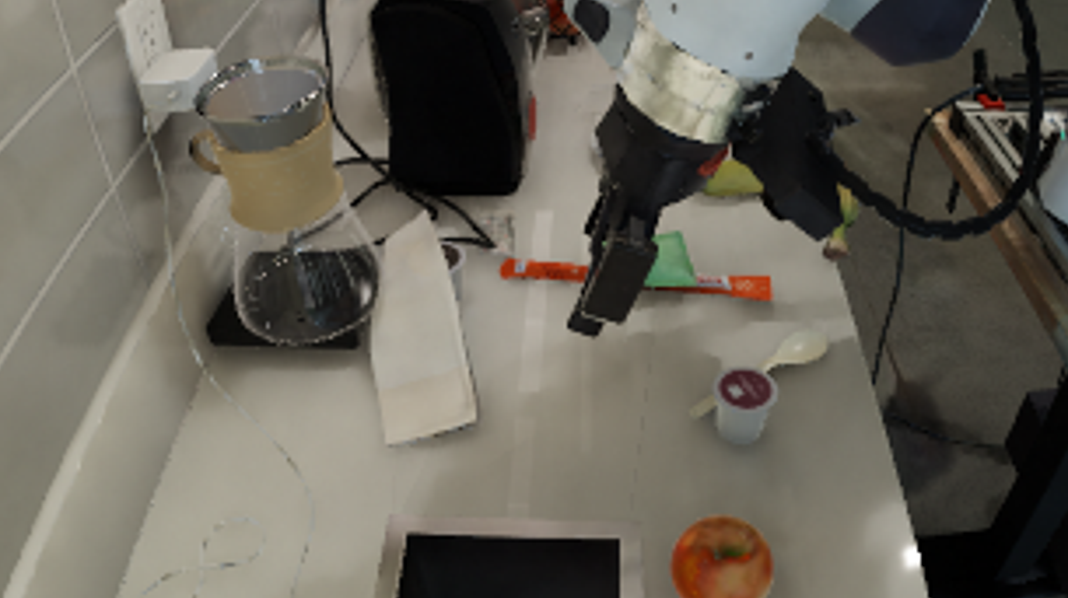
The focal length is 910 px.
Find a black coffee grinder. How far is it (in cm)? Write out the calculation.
Location: (435, 99)
Edges: (385, 90), (531, 73)
Span in the image = sqrt((531 - 385)**2 + (90 - 73)**2) = 147 px
True span ~ 14.9 cm
Distance = focal length * true span / span in the image = 910 * 14.9 / 147 = 92.2 cm
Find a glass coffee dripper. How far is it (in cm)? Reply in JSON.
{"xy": [292, 173], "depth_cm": 66.1}
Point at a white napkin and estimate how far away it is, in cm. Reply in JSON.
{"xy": [414, 361], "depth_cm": 74.9}
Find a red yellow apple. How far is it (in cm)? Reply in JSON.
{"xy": [730, 550], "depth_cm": 54.9}
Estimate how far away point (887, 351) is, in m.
2.004
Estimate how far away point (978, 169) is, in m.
1.075
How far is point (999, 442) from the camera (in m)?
1.785
